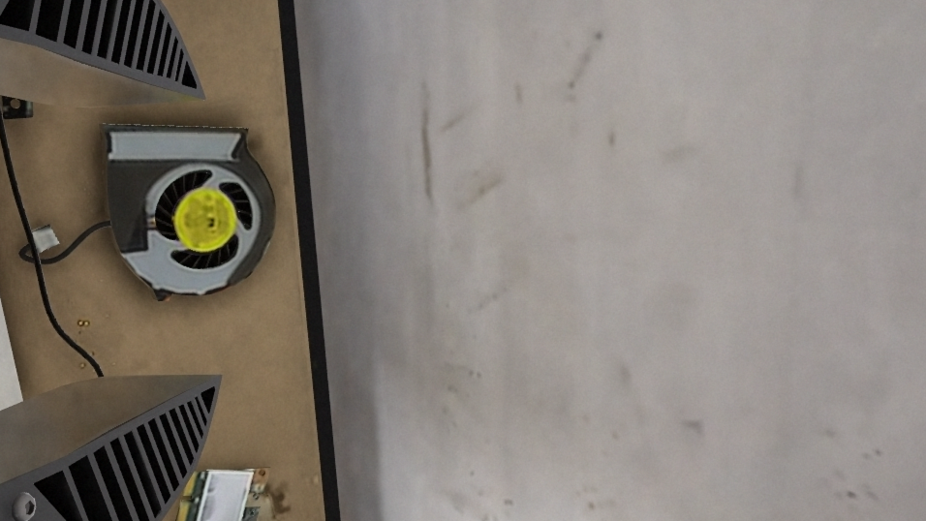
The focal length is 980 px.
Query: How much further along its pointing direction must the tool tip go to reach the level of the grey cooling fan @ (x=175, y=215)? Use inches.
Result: About 3.3 in.
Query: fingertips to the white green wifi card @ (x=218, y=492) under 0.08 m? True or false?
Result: False.
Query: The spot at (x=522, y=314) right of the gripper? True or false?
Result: True.
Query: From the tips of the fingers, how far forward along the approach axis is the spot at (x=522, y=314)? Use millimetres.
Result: About 102 mm.
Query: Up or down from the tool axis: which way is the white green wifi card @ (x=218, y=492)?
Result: Down.
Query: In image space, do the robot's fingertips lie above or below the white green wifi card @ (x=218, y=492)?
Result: Above.
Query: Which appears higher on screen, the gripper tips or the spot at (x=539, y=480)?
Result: The gripper tips.
